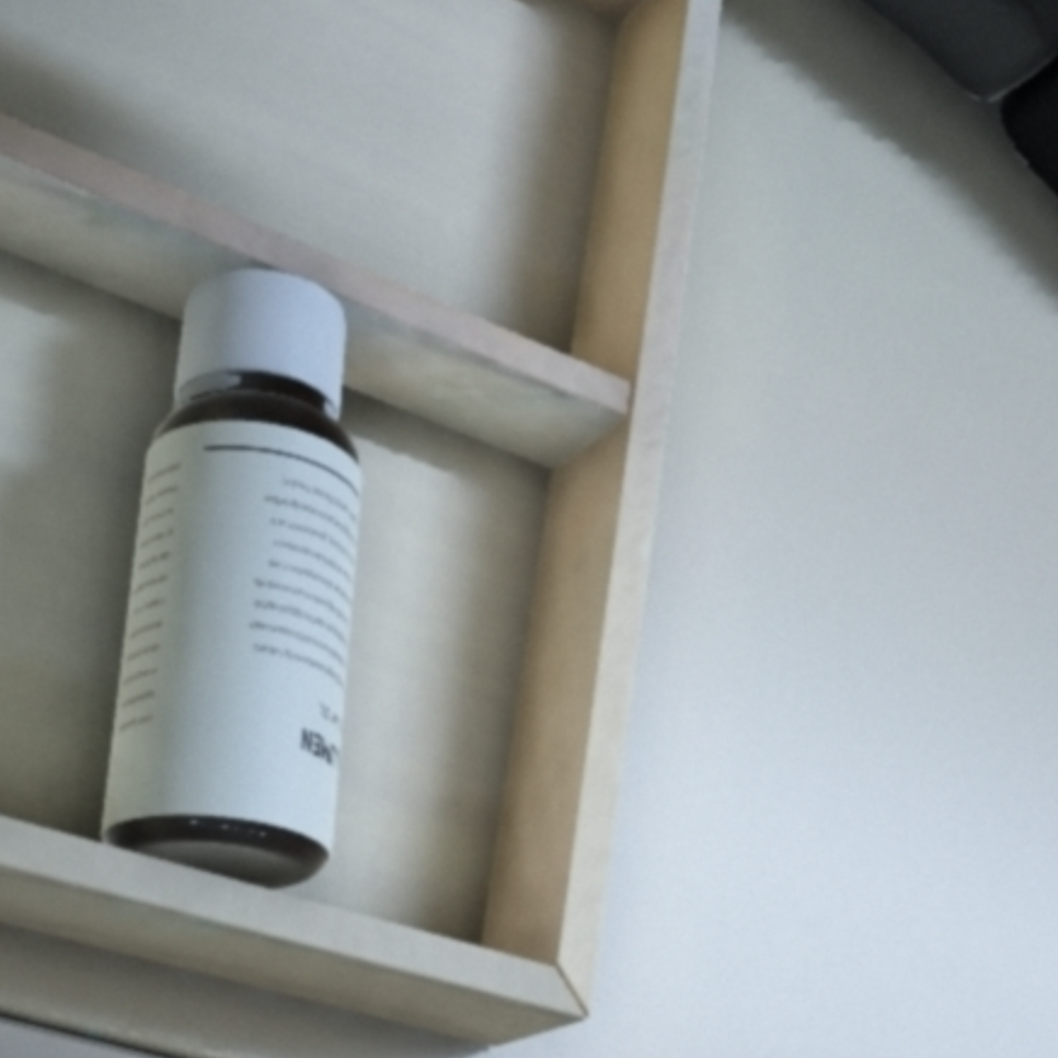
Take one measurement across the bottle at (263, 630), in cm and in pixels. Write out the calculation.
True size ≈ 2.7 cm
Opposite edges: (128, 614), (348, 640)
Size in the image = √((348 − 128)² + (640 − 614)²) = 222 px
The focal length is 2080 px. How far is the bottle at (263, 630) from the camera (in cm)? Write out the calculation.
Distance = focal length × true size ÷ size in the image = 2080 × 2.7 ÷ 222 = 25.3 cm
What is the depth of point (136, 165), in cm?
29.1
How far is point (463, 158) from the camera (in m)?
0.319
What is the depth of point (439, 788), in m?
0.286
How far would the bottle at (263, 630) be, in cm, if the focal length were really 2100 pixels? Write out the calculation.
Distance = focal length × true size ÷ size in the image = 2100 × 2.7 ÷ 222 = 25.5 cm
